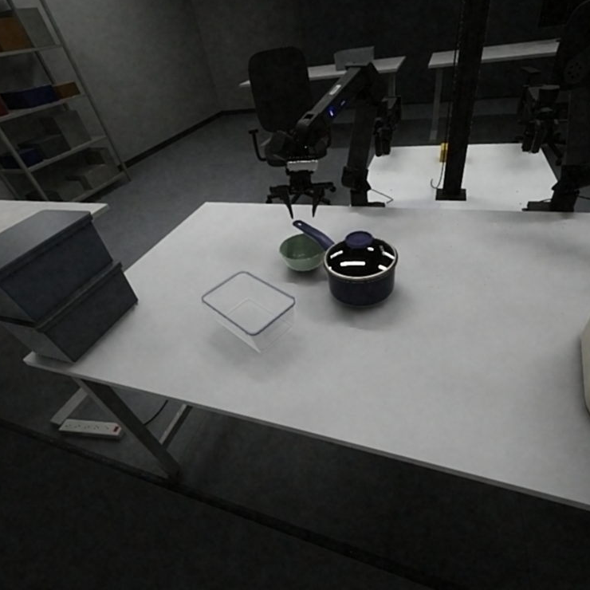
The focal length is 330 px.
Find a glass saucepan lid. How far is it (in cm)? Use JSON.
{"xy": [352, 254], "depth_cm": 75.4}
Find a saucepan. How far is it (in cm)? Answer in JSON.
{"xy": [372, 288], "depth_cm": 73.2}
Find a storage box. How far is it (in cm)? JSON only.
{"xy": [107, 293], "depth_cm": 80.9}
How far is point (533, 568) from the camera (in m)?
0.944
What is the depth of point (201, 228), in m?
1.192
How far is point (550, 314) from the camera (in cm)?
68.6
